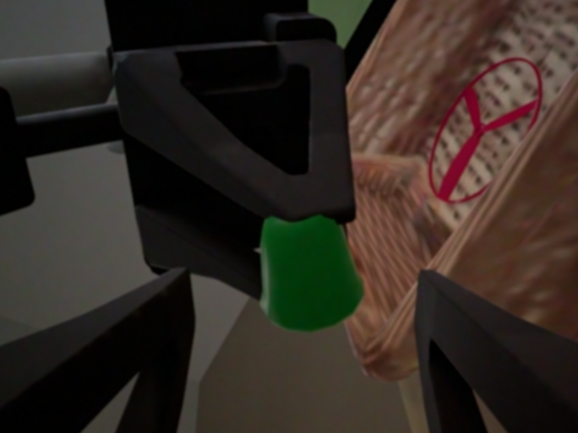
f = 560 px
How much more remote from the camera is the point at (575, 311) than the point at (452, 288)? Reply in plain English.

Looks like 18.4 cm.

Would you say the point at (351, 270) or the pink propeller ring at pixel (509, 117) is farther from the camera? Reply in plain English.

The pink propeller ring at pixel (509, 117) is further away.

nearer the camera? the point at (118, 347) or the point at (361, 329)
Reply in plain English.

It looks like the point at (118, 347) is nearer.

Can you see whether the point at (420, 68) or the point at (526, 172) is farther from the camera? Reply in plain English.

I'd go with the point at (420, 68).

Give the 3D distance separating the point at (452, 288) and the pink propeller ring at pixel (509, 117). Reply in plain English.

About 35.4 cm, straight-line.

